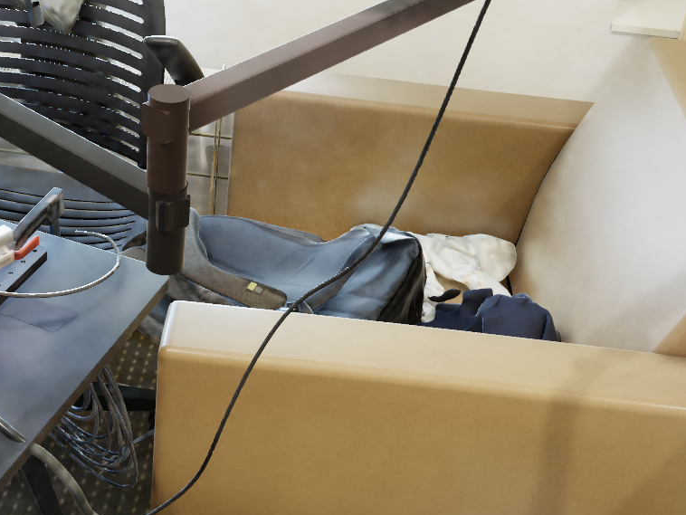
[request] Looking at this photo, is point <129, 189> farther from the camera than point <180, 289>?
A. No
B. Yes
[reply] A
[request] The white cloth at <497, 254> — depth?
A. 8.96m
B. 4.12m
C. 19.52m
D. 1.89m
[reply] D
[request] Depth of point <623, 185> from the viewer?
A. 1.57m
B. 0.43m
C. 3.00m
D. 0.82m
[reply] A
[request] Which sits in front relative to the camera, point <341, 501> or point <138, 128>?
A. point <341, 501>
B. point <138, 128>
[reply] A
